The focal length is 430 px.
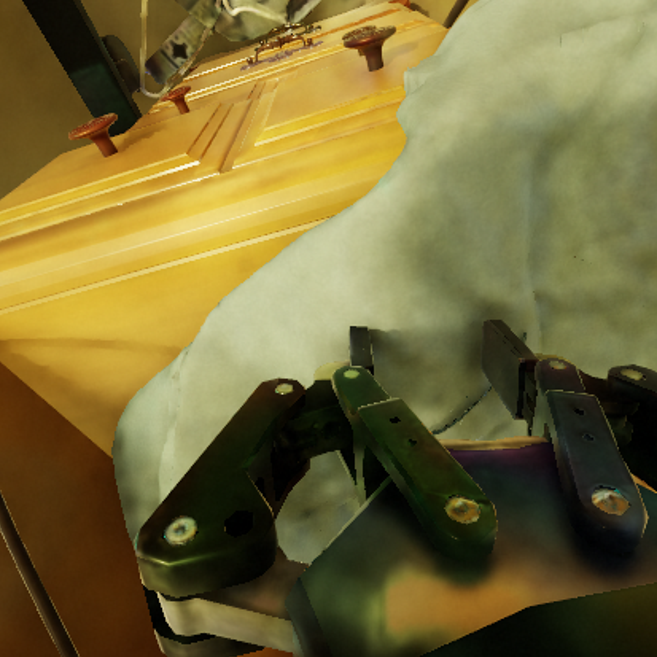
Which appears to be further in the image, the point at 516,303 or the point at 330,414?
the point at 516,303

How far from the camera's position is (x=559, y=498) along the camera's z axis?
82 millimetres

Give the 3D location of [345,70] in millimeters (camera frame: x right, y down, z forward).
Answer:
(12, -172, 276)

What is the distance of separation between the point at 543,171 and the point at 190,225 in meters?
0.16

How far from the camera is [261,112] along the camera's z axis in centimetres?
28.5

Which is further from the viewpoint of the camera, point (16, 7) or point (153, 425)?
point (16, 7)

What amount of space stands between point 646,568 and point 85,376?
28.3 centimetres

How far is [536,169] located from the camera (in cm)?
16.4

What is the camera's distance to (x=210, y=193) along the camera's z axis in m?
0.21

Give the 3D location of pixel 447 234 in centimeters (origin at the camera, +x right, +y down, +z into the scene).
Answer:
(4.2, -3.3, 14.7)

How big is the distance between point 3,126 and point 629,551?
120.0cm

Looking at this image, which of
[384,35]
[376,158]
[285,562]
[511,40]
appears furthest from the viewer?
[384,35]

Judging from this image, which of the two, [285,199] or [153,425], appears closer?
[285,199]

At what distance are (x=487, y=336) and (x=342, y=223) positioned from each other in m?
0.07

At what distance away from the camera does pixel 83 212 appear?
0.24 m

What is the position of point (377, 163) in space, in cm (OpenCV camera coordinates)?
(2.2, -7.5, 18.8)

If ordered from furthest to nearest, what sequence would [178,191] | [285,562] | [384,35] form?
[384,35] → [178,191] → [285,562]

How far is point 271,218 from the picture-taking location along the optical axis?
0.20m

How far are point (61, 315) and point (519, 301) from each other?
9.10 inches

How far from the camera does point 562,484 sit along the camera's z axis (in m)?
0.08

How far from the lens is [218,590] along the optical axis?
0.257 ft

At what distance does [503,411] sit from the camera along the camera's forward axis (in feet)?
0.60

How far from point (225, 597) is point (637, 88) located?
0.678 ft
